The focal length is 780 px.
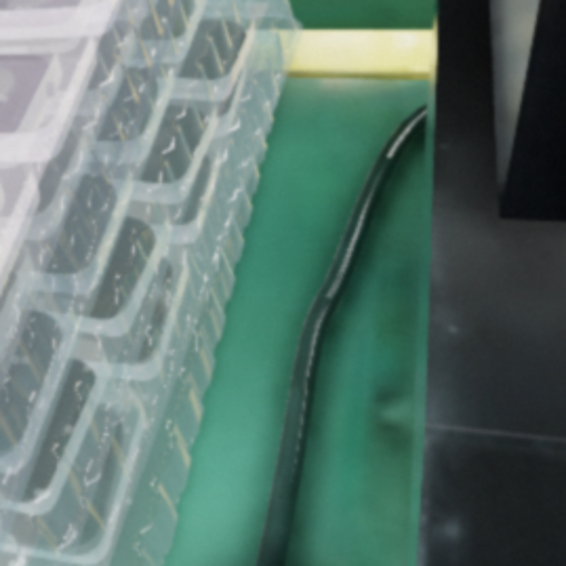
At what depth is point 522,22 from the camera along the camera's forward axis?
0.153m

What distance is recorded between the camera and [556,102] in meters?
0.148

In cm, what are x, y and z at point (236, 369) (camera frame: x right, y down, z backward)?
(-1.6, 2.8, -25.9)

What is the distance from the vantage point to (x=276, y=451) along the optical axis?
0.239 m

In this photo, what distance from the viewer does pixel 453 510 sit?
0.145 meters

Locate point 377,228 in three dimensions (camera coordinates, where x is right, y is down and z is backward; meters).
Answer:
(0.034, -0.021, -0.293)

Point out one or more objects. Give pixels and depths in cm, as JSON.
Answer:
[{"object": "dark power cord", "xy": [276, 514], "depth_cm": 21.8}]

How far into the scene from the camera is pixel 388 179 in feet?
0.989

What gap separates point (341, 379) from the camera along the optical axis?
0.832 feet

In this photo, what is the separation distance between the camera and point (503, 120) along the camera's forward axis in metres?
0.175

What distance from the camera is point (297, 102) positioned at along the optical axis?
0.344 meters
